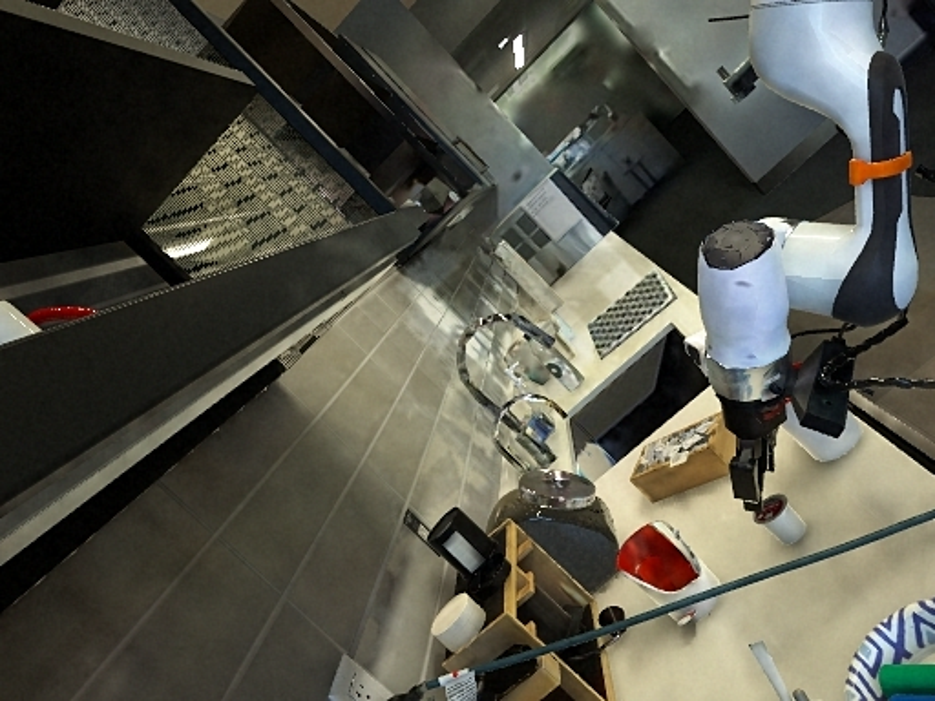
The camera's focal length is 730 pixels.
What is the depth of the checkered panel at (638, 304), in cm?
219.0
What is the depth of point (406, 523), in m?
1.175
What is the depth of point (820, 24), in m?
0.674
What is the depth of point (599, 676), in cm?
98.6
